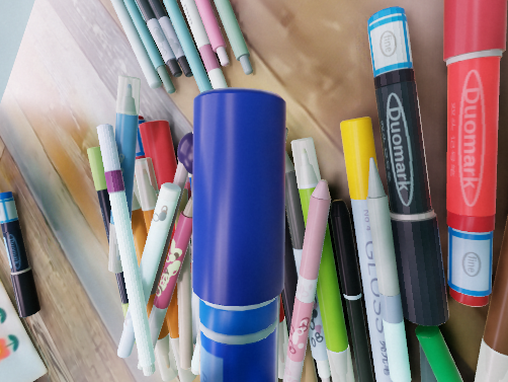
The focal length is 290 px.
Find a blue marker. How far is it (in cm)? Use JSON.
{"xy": [228, 332], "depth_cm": 5.6}
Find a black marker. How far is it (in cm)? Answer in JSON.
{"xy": [7, 217], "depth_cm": 33.0}
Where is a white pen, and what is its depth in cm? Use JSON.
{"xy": [147, 70], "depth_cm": 20.1}
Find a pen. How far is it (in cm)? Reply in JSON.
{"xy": [179, 242], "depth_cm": 17.5}
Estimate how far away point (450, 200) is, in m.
0.123
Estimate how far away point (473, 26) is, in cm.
10.7
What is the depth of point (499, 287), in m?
0.121
